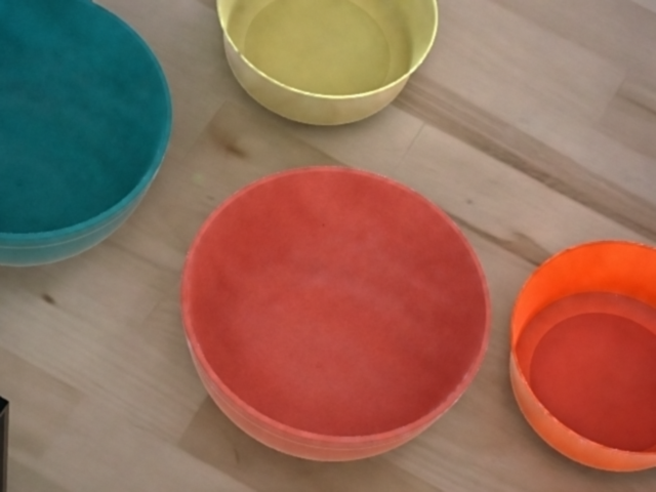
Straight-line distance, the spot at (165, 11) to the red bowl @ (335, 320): 209 mm.
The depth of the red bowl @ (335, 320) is 1025 mm.
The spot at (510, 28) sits 1140 mm from the camera.
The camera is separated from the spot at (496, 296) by 1052 mm.
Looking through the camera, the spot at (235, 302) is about 1011 mm away.
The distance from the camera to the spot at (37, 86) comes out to 1057 mm.
